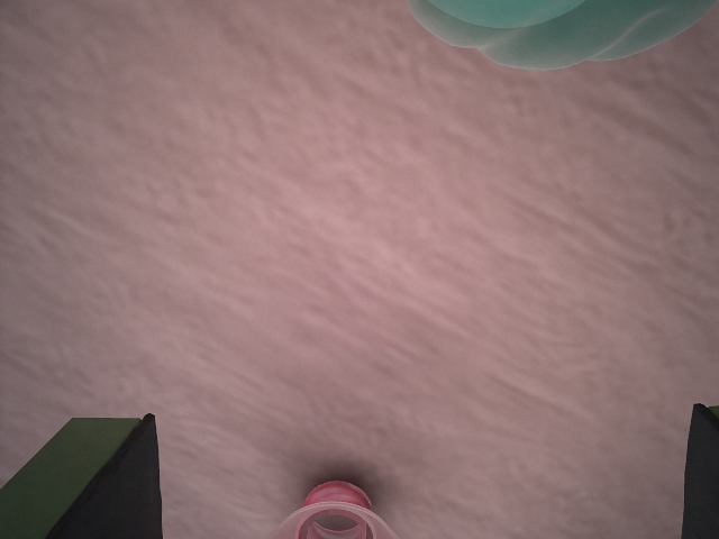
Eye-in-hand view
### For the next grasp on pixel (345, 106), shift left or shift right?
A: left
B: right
A

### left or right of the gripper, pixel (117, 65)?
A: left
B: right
A

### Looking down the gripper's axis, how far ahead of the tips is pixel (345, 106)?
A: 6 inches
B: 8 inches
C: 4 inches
A

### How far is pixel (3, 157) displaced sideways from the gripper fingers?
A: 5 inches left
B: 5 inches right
A

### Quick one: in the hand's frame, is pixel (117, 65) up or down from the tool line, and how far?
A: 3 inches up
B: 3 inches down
A

